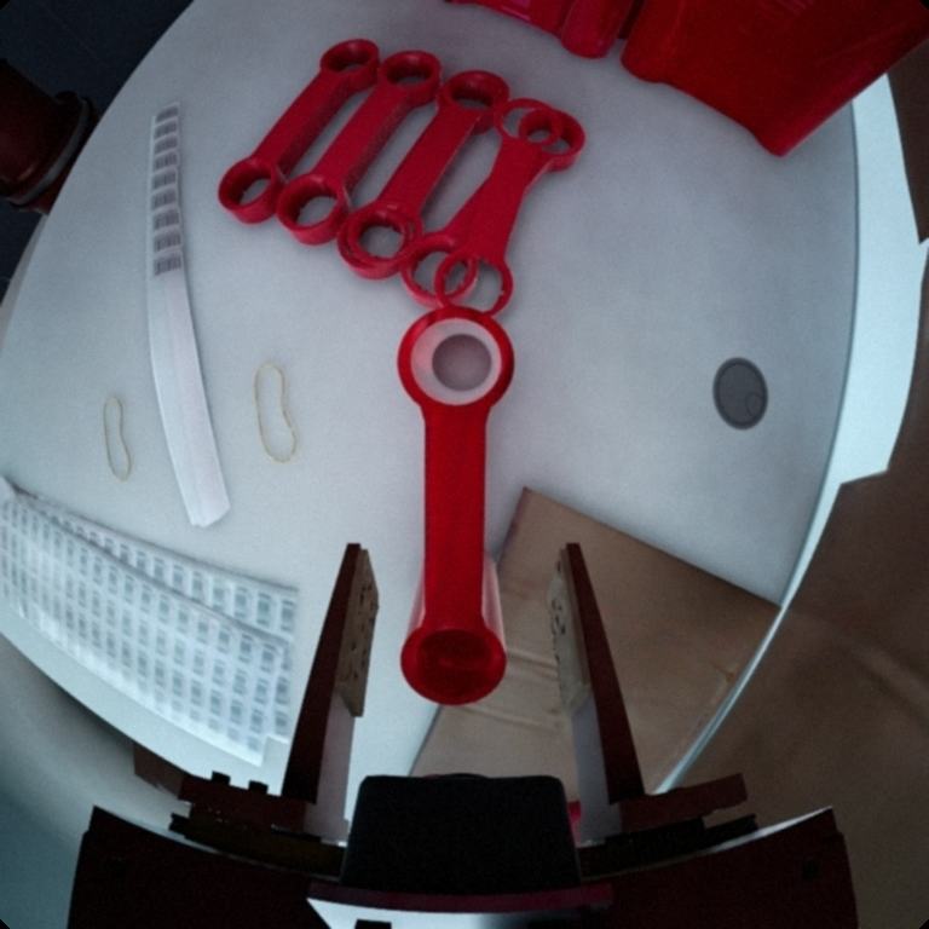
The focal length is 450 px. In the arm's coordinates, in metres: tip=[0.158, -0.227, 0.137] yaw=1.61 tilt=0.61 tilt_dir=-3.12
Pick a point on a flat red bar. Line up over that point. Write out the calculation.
Flat red bar: pixel (434, 159)
Spot straight below the gripper: (462, 540)
Error right in the image ~ -0.015 m
Error up in the image ~ 0.189 m
Image right, in the arm's axes = (cos(yaw), sin(yaw)) = (cos(1.61), sin(1.61)) = (-0.039, 0.999)
Image up, in the arm's axes = (-sin(yaw), cos(yaw)) = (-0.999, -0.039)
Move = error right * image right + error up * image up = -0.015 * (-0.039, 0.999) + 0.189 * (-0.999, -0.039) = (-0.188, -0.022) m
New position = tip + move = (0.158, -0.227) + (-0.188, -0.022) = (-0.030, -0.249) m
Length of the move = sqrt((-0.188)**2 + (-0.022)**2) = 0.189 m
Lined up already (within 0.02 m)? 0.189 >= 0.02, so no
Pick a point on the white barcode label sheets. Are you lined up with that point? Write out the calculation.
White barcode label sheets: pixel (61, 572)
Spot straight below the gripper: (462, 540)
Error right in the image ~ -0.306 m
Error up in the image ~ -0.060 m
Image right, in the arm's axes = (cos(yaw), sin(yaw)) = (cos(1.61), sin(1.61)) = (-0.039, 0.999)
Image up, in the arm's axes = (-sin(yaw), cos(yaw)) = (-0.999, -0.039)
Move = error right * image right + error up * image up = -0.306 * (-0.039, 0.999) + (-0.060) * (-0.999, -0.039) = (0.072, -0.303) m
New position = tip + move = (0.158, -0.227) + (0.072, -0.303) = (0.230, -0.530) m
Length of the move = sqrt(0.072**2 + (-0.303)**2) = 0.311 m
Lined up (within 0.02 m)? 0.311 >= 0.02, so no
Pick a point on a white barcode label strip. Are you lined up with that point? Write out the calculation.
White barcode label strip: pixel (192, 419)
Spot straight below the gripper: (462, 540)
Error right in the image ~ -0.158 m
Error up in the image ~ 0.049 m
Image right, in the arm's axes = (cos(yaw), sin(yaw)) = (cos(1.61), sin(1.61)) = (-0.039, 0.999)
Image up, in the arm's axes = (-sin(yaw), cos(yaw)) = (-0.999, -0.039)
Move = error right * image right + error up * image up = -0.158 * (-0.039, 0.999) + 0.049 * (-0.999, -0.039) = (-0.043, -0.160) m
New position = tip + move = (0.158, -0.227) + (-0.043, -0.160) = (0.115, -0.387) m
Length of the move = sqrt((-0.043)**2 + (-0.160)**2) = 0.166 m
Lined up (within 0.02 m)? 0.166 >= 0.02, so no
